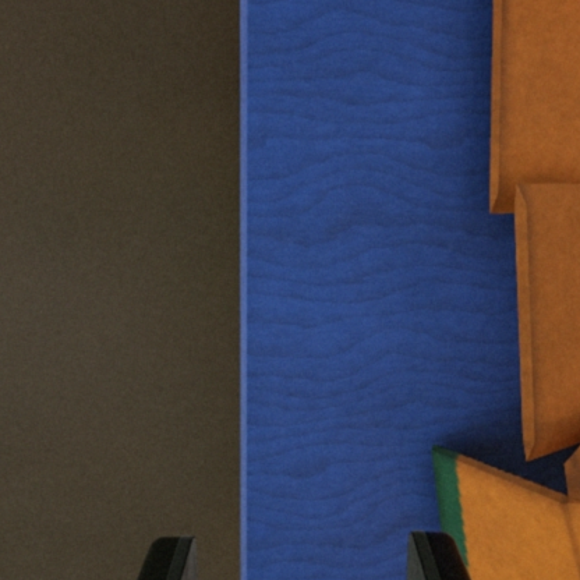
(1) Camera-to-pixel (346,84) range? [centimeters]
Solution: approx. 17.7 cm
(2) Is pixel (222,13) or pixel (246,205) the nearer one?
Solution: pixel (246,205)
(3) How far does the camera sit from pixel (423,515)? [centimeters]
Solution: approx. 21.0 cm
(4) How much is the distance from pixel (509,250) to pixel (246,205)? [centimeters]
Solution: approx. 8.9 cm
(5) Tell me the distance between the camera and pixel (377,407). [centimeters]
Solution: approx. 19.9 cm
(6) In this image, is pixel (509,250) over 40 cm away from the camera?
Solution: no
